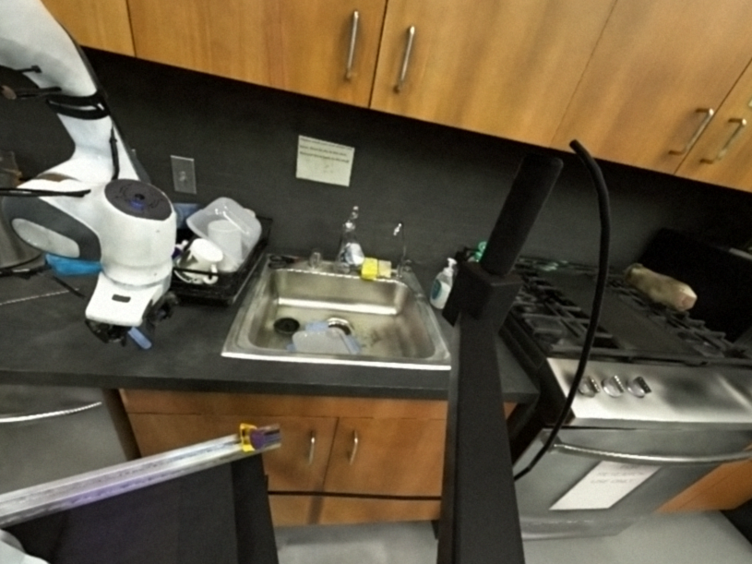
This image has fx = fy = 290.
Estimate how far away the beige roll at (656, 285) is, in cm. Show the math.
Actual size ≈ 30.2 cm
Opposite edges: (623, 270), (693, 303)
Size in pixels = √((693 - 623)² + (303 - 270)²) = 77 px
Distance = focal length · actual size / size in pixels = 290 · 30.2 / 77 = 113.7 cm
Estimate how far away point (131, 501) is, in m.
0.367
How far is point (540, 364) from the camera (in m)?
0.709
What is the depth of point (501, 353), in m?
0.805
